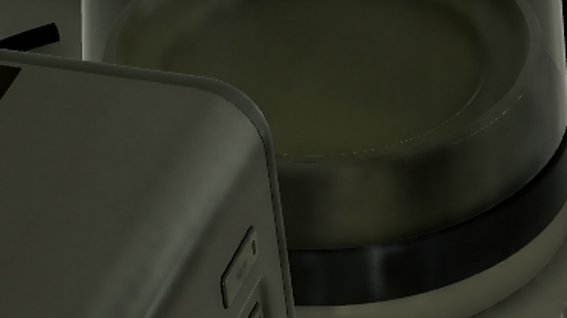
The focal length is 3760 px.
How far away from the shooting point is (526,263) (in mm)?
1252

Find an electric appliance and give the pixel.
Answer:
[424, 314]

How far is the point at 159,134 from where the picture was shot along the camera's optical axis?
3.244ft

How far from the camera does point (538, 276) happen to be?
1.26 meters

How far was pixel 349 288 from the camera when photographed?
4.001 ft

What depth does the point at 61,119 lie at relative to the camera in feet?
3.27

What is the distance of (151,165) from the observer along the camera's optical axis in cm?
97.7

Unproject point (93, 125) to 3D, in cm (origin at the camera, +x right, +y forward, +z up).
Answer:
(-5.0, 99.4, 0.9)

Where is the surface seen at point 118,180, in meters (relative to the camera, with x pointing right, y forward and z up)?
(-0.043, 0.972, -0.006)

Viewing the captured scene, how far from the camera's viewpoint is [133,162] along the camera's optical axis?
0.98 m

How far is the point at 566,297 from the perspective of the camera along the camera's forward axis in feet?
4.11
